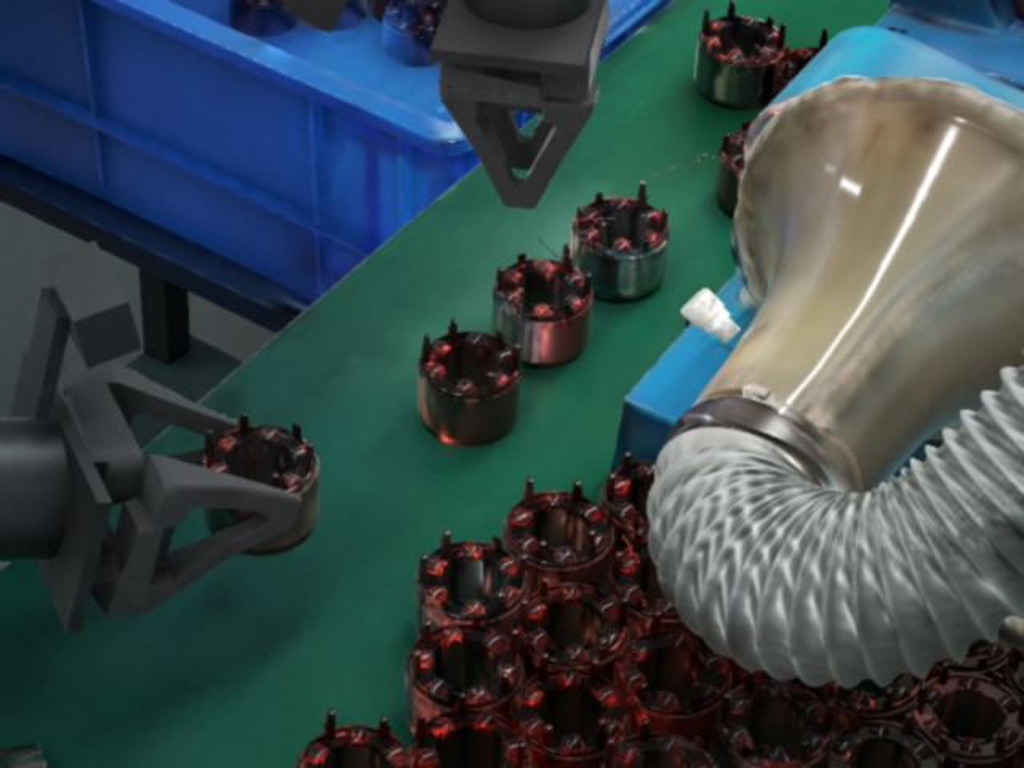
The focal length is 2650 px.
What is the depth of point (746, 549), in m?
0.951
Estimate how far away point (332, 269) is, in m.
1.564
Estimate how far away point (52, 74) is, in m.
1.612
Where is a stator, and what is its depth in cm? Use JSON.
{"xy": [541, 301], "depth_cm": 131.4}
